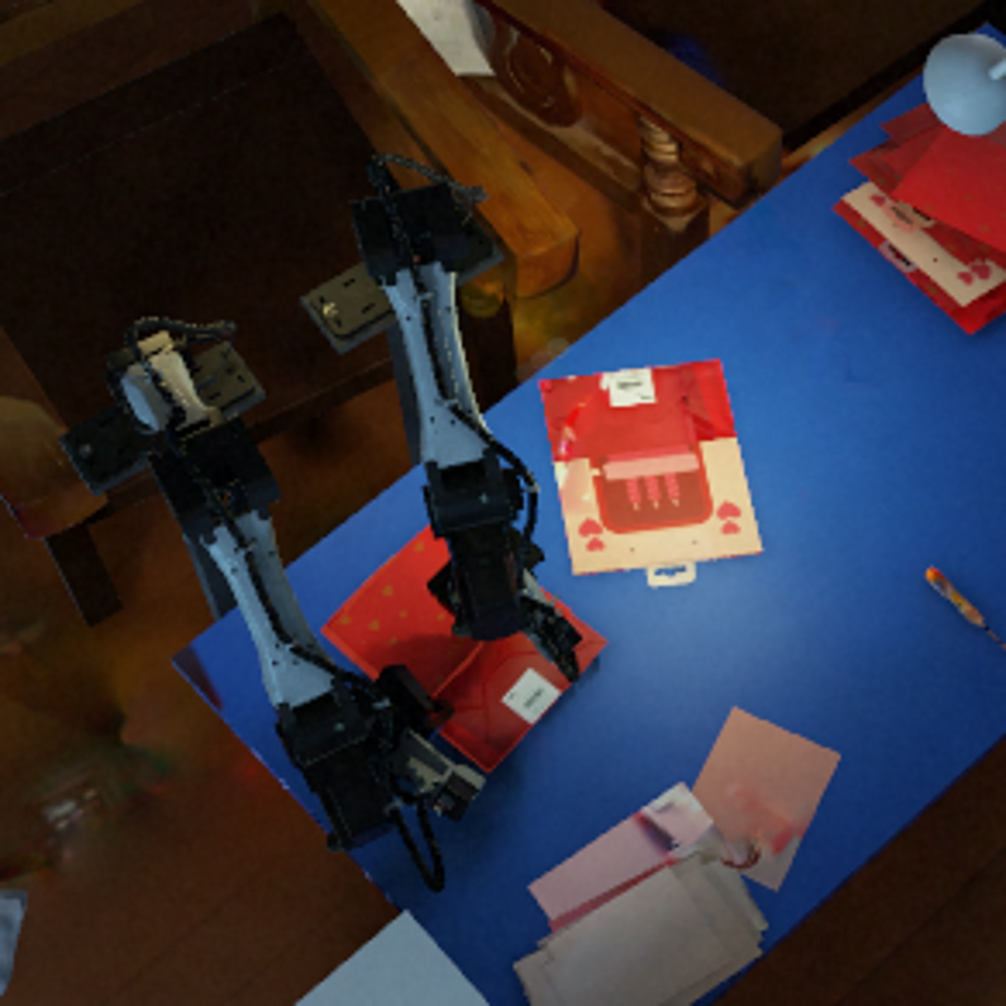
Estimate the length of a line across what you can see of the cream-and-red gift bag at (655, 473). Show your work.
Real span ≈ 19.2 cm
Endpoints: (558, 491), (740, 458)
Span in pixels = √((740 - 558)² + (491 - 458)²) = 185 px
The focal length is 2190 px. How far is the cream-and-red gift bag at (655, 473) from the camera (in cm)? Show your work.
Depth = focal length × real span / span in pixels = 2190 × 19.2 / 185 = 227.3 cm
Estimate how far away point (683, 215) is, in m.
2.676
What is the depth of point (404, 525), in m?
2.297
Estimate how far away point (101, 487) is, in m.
2.275
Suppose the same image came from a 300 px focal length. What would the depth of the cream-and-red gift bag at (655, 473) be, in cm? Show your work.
Depth = focal length × real span / span in pixels = 300 × 19.2 / 185 = 31.1 cm
